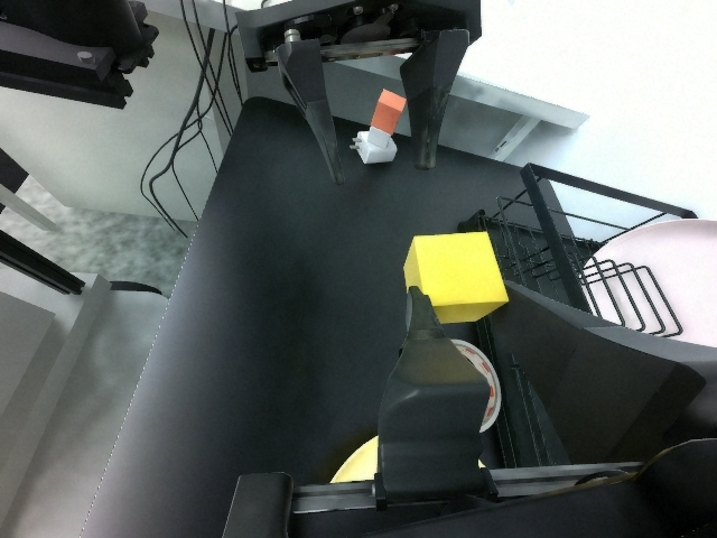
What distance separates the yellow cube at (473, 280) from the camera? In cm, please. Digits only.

10.9

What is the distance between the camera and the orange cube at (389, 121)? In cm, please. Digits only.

35.8

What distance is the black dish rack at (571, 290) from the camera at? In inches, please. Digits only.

8.9

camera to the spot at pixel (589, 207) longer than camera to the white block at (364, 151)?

Yes

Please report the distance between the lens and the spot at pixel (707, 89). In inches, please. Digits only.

14.6

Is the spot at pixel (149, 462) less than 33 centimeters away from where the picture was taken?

Yes

